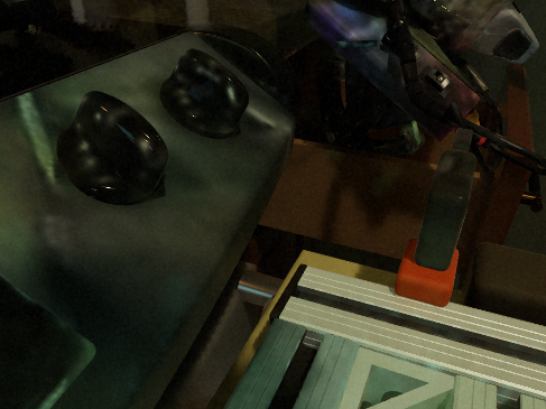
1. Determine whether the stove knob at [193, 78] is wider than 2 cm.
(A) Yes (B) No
A
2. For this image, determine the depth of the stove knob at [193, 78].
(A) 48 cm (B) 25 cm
B
